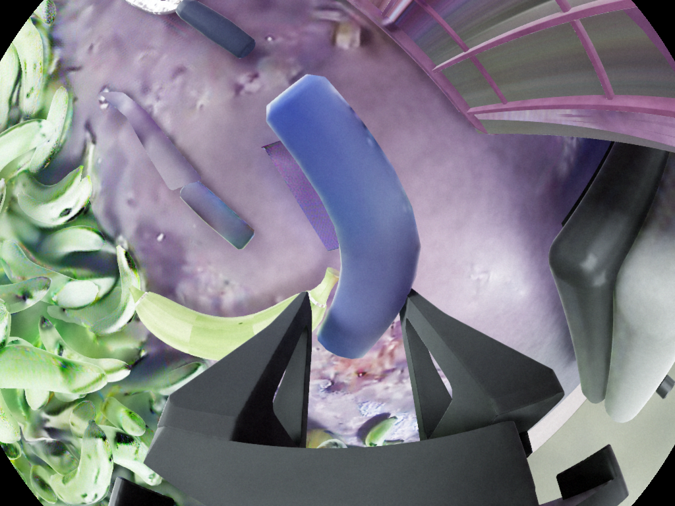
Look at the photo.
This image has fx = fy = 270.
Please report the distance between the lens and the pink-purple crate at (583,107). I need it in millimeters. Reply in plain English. It's about 72mm away.
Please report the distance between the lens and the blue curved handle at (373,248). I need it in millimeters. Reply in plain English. It's about 79mm away.
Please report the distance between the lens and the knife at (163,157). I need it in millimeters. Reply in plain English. It's about 168mm away.
